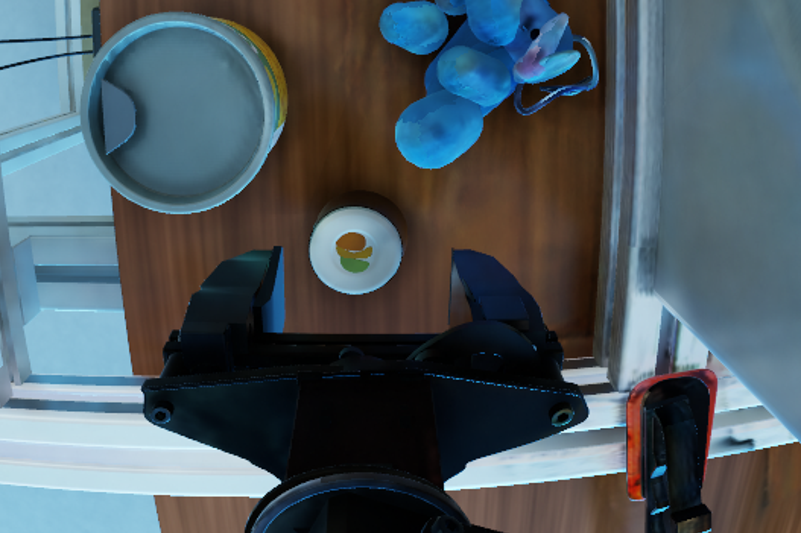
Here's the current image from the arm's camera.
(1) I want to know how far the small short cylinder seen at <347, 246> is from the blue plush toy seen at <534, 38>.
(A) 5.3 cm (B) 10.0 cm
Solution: B
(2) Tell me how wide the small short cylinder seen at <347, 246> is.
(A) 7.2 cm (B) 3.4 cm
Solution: B
